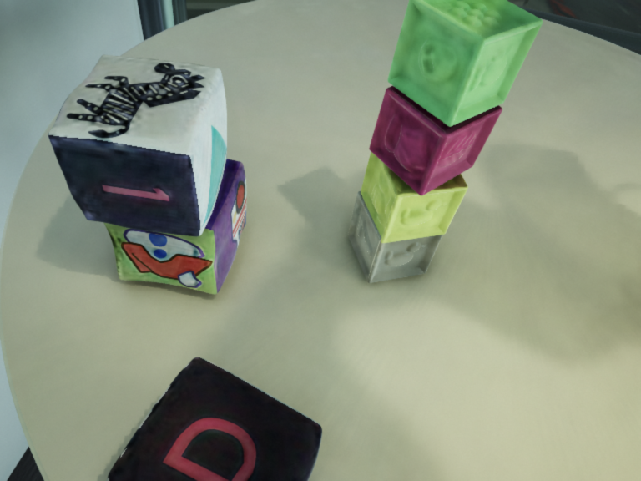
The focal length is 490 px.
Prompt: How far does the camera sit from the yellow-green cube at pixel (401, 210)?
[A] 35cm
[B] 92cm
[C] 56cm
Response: A

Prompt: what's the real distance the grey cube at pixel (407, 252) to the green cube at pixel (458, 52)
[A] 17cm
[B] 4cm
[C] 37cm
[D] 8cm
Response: A

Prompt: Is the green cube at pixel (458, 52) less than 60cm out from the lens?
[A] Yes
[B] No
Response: A

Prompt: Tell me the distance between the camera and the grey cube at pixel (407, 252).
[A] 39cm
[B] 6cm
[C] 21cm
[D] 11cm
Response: A

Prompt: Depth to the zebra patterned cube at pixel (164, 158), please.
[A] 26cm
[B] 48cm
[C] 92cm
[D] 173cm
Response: A

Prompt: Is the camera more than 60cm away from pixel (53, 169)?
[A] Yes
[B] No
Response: B

